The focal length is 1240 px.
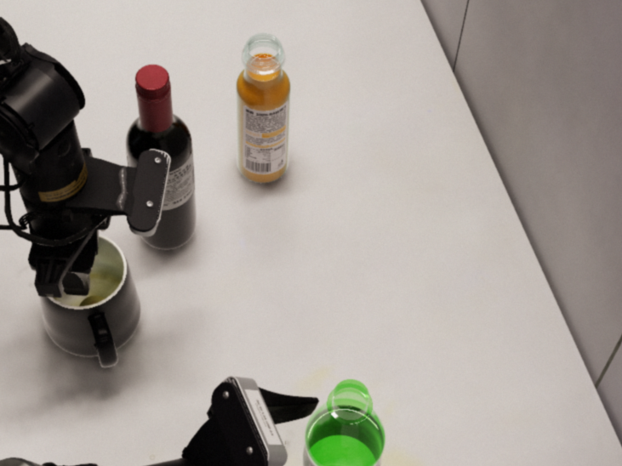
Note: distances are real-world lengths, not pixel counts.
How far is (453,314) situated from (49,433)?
1.323 feet

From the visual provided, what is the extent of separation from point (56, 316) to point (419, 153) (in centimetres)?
43.2

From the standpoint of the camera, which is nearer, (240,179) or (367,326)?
(367,326)

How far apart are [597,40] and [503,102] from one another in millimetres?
252

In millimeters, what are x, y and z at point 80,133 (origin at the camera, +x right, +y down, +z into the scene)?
(-247, -106, 1319)

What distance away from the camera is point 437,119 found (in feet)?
4.419

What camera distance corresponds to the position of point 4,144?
933 millimetres

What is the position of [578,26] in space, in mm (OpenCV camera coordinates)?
(225, -174, 1047)

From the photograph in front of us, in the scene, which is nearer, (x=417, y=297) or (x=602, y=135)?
(x=602, y=135)

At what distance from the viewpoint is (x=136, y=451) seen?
112.6 centimetres

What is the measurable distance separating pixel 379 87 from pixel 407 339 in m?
0.315

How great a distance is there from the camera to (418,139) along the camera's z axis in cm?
133.1

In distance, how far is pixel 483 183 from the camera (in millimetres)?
1303

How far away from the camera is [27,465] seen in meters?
0.802

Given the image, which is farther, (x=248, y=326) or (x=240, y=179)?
(x=240, y=179)

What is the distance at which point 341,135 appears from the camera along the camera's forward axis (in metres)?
1.330

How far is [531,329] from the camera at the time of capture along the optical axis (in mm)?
1210
